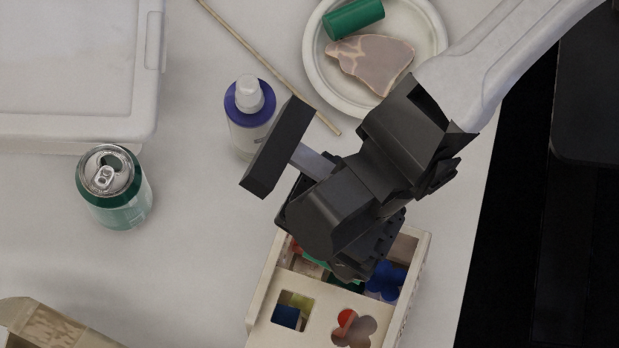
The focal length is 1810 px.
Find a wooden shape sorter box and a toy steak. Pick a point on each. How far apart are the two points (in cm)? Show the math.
Wooden shape sorter box: pixel (381, 323), depth ≈ 170.5 cm
Toy steak: pixel (379, 68), depth ≈ 187.9 cm
Gap across the image ≈ 26.0 cm
Depth gap = 187.9 − 170.5 = 17.4 cm
Distance = √(gap across the image² + depth gap²) = √(26.0² + 17.4²) = 31.3 cm
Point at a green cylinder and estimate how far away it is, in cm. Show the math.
Position in the image: (372, 13)
Edge pixels: (325, 29), (381, 3)
Apparent size = √((381 − 325)² + (29 − 3)²) = 62 px
Real size ≈ 6.5 cm
Distance = focal length × real size ÷ apparent size = 1810 × 6.5 ÷ 62 = 189.8 cm
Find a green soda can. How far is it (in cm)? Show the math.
Position in the image: (111, 174)
Edge pixels: (84, 201), (143, 172)
Apparent size = √((143 − 84)² + (201 − 172)²) = 66 px
Real size ≈ 6.4 cm
Distance = focal length × real size ÷ apparent size = 1810 × 6.4 ÷ 66 = 175.5 cm
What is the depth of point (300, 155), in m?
1.557
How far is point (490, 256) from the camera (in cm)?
262.5
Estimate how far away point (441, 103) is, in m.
1.428
